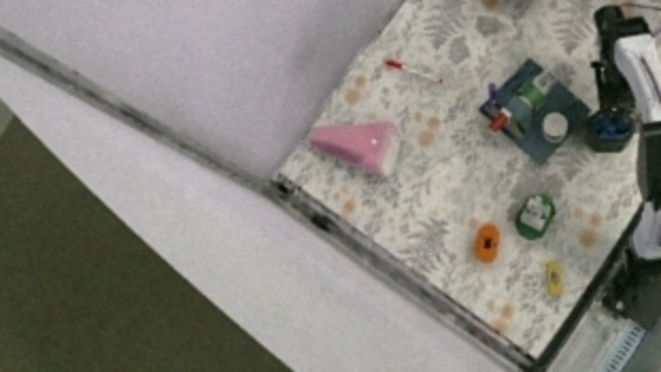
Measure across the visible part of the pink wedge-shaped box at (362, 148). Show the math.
Real size ≈ 18.3 cm
Opposite edges: (316, 148), (399, 148)
Size in the image = 399 − 316 = 83 px
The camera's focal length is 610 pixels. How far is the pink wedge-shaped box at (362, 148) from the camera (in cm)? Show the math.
Depth = focal length × real size / size in the image = 610 × 18.3 / 83 = 134.5 cm
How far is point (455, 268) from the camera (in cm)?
124.0
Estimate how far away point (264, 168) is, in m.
1.385
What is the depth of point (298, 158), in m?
1.402
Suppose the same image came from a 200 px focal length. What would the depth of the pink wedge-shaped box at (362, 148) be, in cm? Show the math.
Depth = focal length × real size / size in the image = 200 × 18.3 / 83 = 44.1 cm
